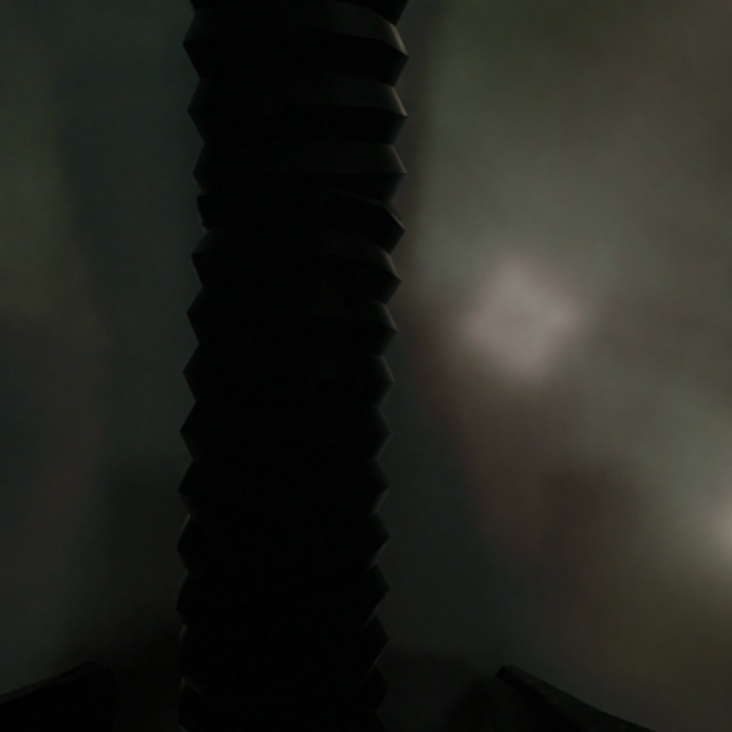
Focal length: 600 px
In the image from the wrist camera, what shift lines the gripper up on pixel 352,152?
(1) 0.012 meters right and 0.098 meters down
(2) 0.012 meters right and 0.098 meters up
Answer: 2
Distance of pixel 326,29 from the lens?
(1) 0.049 meters
(2) 0.082 meters
Answer: 2
For alignment with pixel 369,82, is a rightward move of the end effector required?
(1) No
(2) Yes
Answer: 2
What's the z-distance of pixel 369,82 from the camera?
(1) 0.089 meters
(2) 0.061 meters
Answer: 1
